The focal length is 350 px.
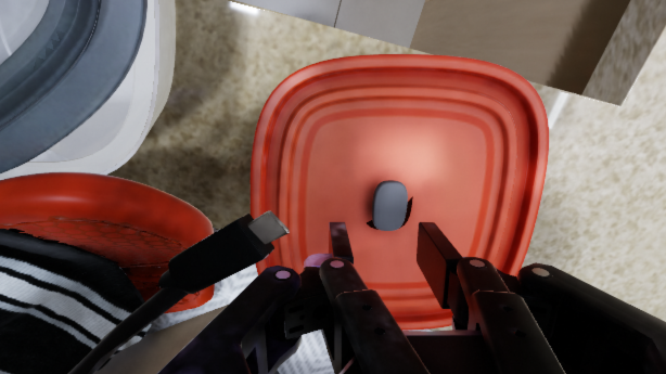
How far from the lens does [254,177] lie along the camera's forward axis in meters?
0.186

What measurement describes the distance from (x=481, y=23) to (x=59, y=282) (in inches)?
24.47

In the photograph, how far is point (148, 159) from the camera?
246 millimetres

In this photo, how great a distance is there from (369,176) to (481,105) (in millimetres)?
68

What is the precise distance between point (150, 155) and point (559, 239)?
0.319 metres

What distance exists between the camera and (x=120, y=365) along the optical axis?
0.276 m

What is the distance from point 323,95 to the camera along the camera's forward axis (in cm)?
17.7

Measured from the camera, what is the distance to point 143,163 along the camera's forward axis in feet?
0.808

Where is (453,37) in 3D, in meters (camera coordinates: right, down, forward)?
(0.224, -0.280, 0.653)

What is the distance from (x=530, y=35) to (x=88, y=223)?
482 mm

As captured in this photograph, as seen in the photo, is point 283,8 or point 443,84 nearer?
point 443,84

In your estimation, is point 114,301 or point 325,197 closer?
point 325,197

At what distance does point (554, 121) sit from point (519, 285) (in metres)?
0.176

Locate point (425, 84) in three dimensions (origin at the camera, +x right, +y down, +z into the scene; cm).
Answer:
(4.8, -5.4, 18.2)

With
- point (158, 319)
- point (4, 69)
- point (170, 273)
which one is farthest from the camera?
point (158, 319)

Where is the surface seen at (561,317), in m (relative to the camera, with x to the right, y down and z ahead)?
(0.076, 0.043, 0.123)

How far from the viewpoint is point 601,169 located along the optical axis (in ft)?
0.869

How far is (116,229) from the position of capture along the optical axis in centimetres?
16.5

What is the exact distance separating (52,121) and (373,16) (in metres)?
0.984

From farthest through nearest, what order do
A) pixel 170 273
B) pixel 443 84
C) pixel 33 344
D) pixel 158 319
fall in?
pixel 158 319
pixel 33 344
pixel 443 84
pixel 170 273

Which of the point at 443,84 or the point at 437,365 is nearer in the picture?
the point at 437,365

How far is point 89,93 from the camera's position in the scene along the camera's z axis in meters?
0.137

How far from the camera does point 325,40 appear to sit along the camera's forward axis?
221mm
